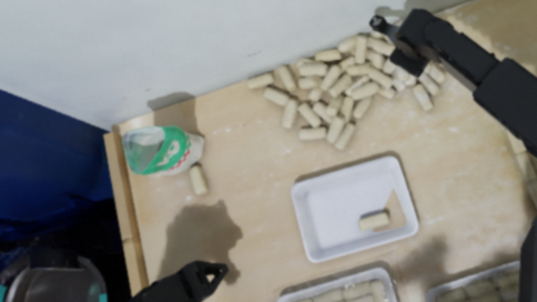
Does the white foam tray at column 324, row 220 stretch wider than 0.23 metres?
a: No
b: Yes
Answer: a
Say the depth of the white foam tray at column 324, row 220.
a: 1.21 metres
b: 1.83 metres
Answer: a
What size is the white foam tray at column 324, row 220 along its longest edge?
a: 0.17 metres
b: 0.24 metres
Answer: b
